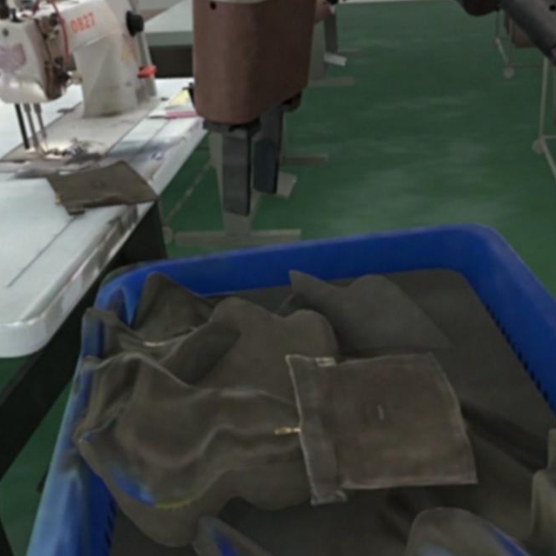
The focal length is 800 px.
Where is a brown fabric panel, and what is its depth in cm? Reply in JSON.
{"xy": [107, 191], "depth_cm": 116.8}
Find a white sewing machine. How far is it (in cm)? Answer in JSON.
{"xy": [99, 56], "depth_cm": 152.0}
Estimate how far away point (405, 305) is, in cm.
89.8
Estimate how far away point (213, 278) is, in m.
1.034
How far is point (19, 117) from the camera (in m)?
1.309
